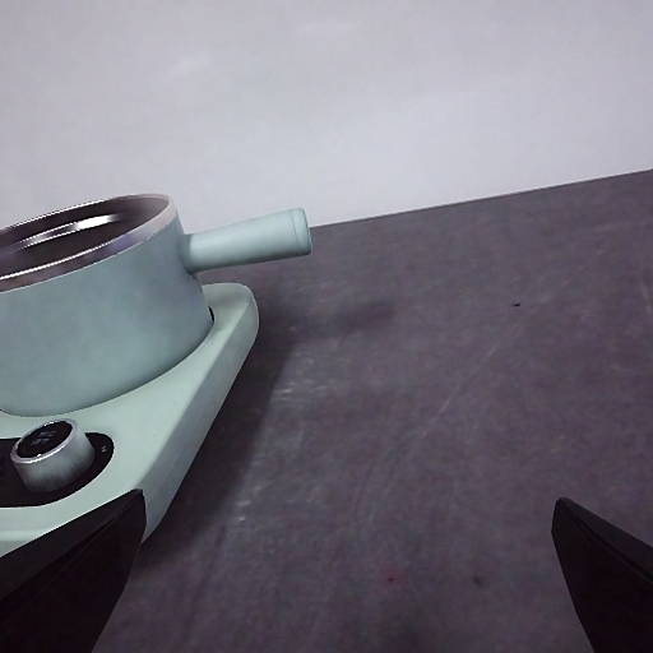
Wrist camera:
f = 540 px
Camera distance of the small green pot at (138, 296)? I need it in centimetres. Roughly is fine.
31 centimetres

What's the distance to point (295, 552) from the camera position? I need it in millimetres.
266 millimetres

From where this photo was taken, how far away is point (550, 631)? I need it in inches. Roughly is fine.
8 inches

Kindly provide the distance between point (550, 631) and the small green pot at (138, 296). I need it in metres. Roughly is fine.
0.26 metres

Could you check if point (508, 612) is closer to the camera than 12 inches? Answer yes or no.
yes

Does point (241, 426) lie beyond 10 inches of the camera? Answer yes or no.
yes

